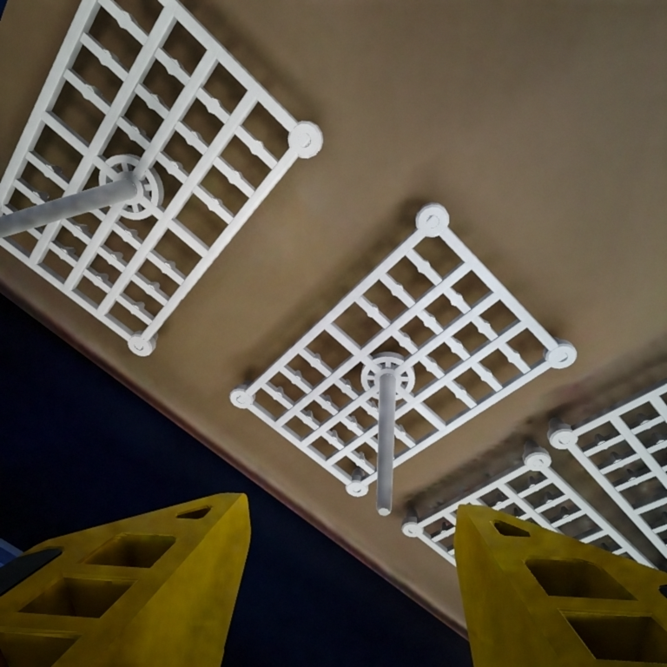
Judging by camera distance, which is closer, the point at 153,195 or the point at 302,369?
the point at 153,195

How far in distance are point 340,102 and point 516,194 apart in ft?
0.177

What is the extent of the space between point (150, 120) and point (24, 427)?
0.367 ft

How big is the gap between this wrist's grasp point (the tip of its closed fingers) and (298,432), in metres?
0.079

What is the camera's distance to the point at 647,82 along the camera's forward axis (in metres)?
0.102

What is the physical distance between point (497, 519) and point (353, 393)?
7.2 cm

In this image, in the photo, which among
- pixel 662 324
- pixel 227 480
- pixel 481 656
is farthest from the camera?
pixel 227 480

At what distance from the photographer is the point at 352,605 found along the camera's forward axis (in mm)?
198

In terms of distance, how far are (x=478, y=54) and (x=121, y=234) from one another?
4.31 inches

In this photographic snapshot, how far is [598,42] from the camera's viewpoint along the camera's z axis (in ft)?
0.327

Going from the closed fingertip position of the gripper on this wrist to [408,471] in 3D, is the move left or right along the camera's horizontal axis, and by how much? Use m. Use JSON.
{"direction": "right", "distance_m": 0.027}

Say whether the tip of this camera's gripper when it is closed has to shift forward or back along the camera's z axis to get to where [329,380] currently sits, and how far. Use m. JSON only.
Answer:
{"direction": "forward", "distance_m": 0.051}

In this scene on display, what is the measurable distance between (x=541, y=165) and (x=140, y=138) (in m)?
0.108

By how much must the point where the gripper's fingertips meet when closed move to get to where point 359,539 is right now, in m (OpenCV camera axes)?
(0.009, 0.055, 0.103)

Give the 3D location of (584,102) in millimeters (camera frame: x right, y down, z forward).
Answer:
(63, -58, 105)

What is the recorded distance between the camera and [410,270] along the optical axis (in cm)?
13.1

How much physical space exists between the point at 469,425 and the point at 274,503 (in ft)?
0.341

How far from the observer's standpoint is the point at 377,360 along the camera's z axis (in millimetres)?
137

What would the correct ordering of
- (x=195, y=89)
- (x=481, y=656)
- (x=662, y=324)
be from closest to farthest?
(x=481, y=656)
(x=195, y=89)
(x=662, y=324)

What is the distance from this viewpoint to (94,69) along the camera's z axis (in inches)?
4.58

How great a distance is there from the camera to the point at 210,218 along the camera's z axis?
0.132 metres

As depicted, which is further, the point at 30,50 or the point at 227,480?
the point at 227,480

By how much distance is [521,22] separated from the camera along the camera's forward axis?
0.100m

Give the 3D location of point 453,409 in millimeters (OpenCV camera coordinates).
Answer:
(44, 28, 154)

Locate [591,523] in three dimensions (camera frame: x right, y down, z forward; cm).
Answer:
(10.4, 7.7, 17.1)

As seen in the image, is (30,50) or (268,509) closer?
(30,50)

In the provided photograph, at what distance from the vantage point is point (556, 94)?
105 mm
